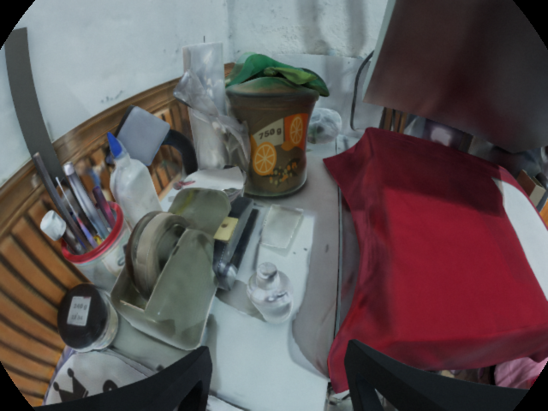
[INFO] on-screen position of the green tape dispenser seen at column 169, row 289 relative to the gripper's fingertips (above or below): Above.
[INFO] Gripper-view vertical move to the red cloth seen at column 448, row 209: Up.
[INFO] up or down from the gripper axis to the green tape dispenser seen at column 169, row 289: Down.
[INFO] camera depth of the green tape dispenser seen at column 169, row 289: 0.151 m.
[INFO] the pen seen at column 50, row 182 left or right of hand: Left.
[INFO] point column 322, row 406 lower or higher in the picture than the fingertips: Lower.
